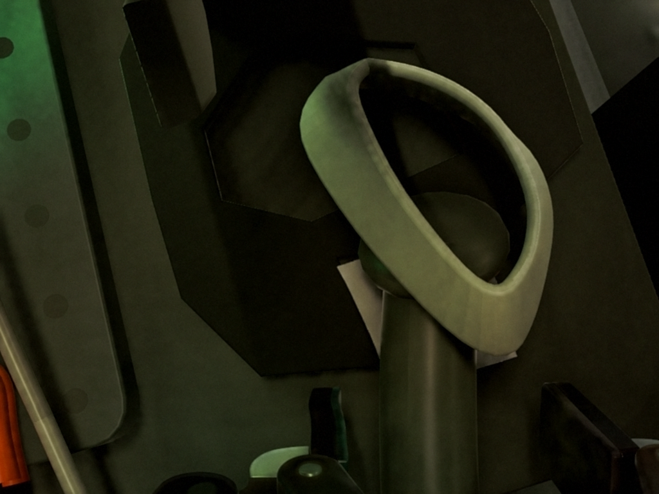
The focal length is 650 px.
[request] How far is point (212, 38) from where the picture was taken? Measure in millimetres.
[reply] 197 mm.
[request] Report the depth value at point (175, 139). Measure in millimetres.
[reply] Estimated at 191 mm.
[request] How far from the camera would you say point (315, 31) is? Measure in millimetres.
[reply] Somewhere near 199 mm.
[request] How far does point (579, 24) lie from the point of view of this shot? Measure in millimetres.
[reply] 1148 mm or so.
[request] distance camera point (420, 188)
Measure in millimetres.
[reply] About 191 mm.
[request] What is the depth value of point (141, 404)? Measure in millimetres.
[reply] It's 181 mm away.
